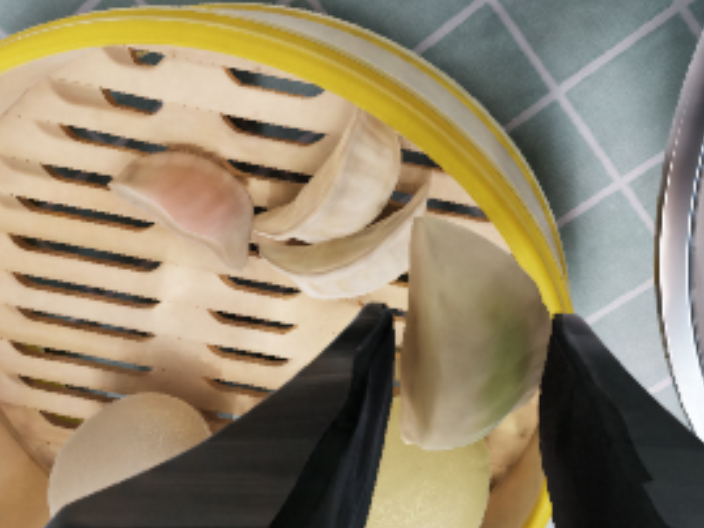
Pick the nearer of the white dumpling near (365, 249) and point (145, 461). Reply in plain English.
For the white dumpling near (365, 249) versus point (145, 461), closer to the camera is the white dumpling near (365, 249).
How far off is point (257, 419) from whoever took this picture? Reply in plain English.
Relative to the camera, point (257, 419) sits at a depth of 3.2 inches.
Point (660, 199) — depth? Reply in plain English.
Point (660, 199) is at a depth of 5.5 inches.
